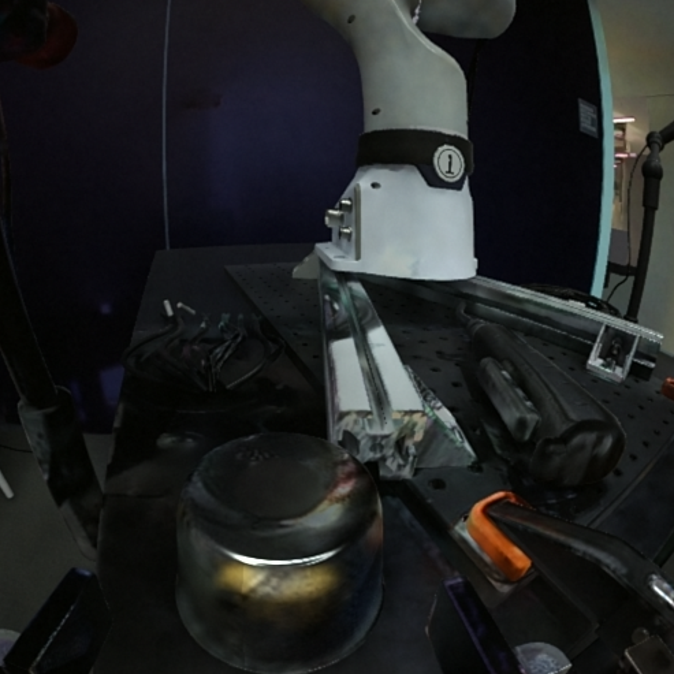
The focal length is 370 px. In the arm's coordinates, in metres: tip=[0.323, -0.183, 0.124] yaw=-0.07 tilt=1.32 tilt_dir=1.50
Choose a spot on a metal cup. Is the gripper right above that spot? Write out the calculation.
Metal cup: at (313, 510)
Going straight down, the gripper lands at: (270, 634)
Offset right in the image ≈ 0.012 m
Offset up in the image ≈ 0.012 m
Image right, in the arm's axes = (cos(yaw), sin(yaw)) = (cos(-0.07), sin(-0.07)) = (0.998, -0.070)
Image up, in the arm's axes = (-sin(yaw), cos(yaw)) = (0.070, 0.998)
Move = offset right × image right + offset up × image up = 0.012 × (0.998, -0.070) + 0.012 × (0.070, 0.998) = (0.013, 0.011) m
Goal = tip + move = (0.323, -0.183) + (0.013, 0.011) = (0.336, -0.172) m
Distance to move = √(0.013² + 0.011²) = 0.017 m
Lined up (within 0.02 m)? 0.017 < 0.02, so yes
